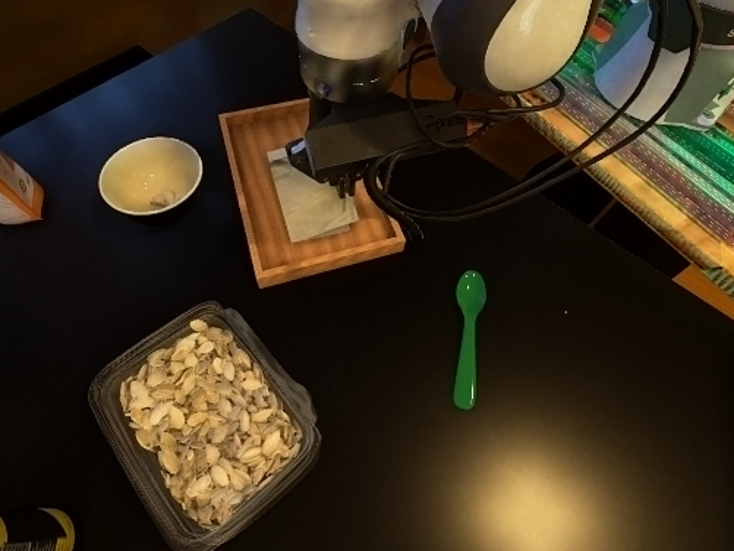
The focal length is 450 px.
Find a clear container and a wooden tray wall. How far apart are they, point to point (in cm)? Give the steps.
Clear container: at (201, 544), depth ≈ 33.0 cm
Wooden tray wall: at (248, 226), depth ≈ 53.7 cm
Difference in the image plane ≈ 24.1 cm
Depth difference = 53.7 − 33.0 = 20.7 cm
Total distance = √(difference in the image plane² + depth difference²) = √(24.1² + 20.7²) = 31.8 cm
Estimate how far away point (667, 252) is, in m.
1.126
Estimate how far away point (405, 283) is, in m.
0.532
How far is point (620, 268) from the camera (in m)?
0.553
